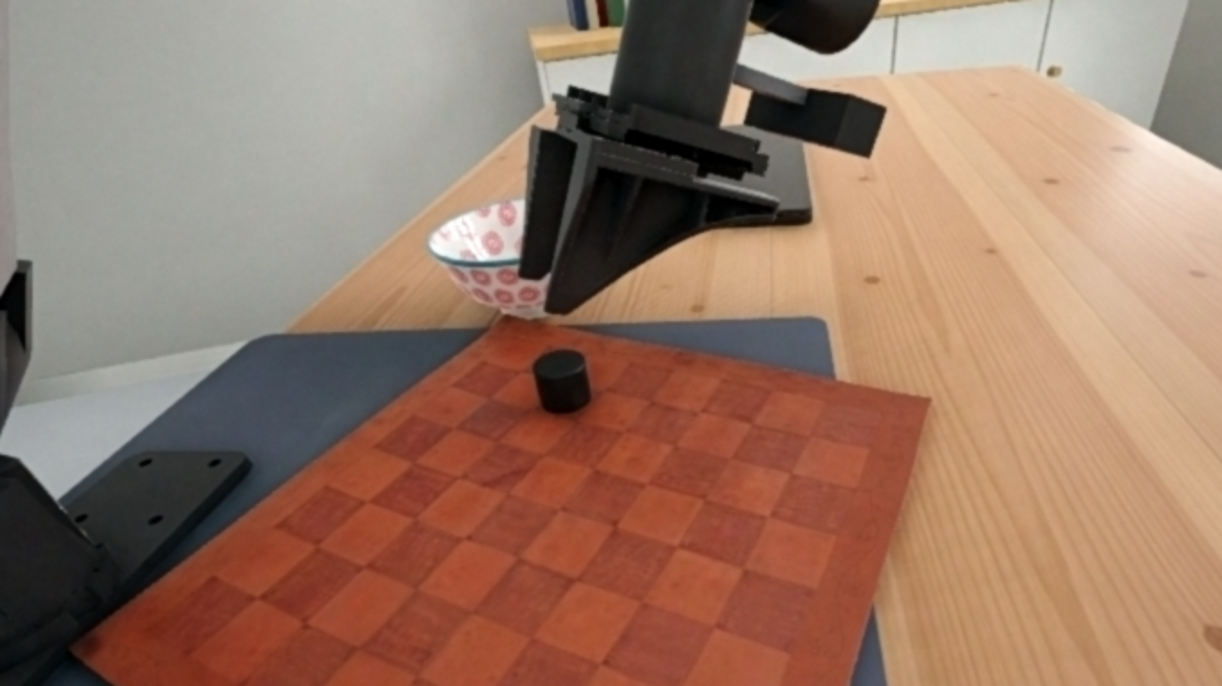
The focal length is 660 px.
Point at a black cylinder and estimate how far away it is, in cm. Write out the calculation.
Position in the image: (556, 383)
Opposite edges: (556, 350), (568, 413)
Apparent size = √((568 - 556)² + (413 - 350)²) = 64 px
Physical size ≈ 3.5 cm
Distance = focal length · physical size / apparent size = 660 · 3.5 / 64 = 36.1 cm
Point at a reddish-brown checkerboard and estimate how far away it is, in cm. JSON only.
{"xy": [722, 629], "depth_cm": 23.7}
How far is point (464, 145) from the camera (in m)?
1.815
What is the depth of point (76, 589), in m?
0.260
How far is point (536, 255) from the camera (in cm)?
35.9
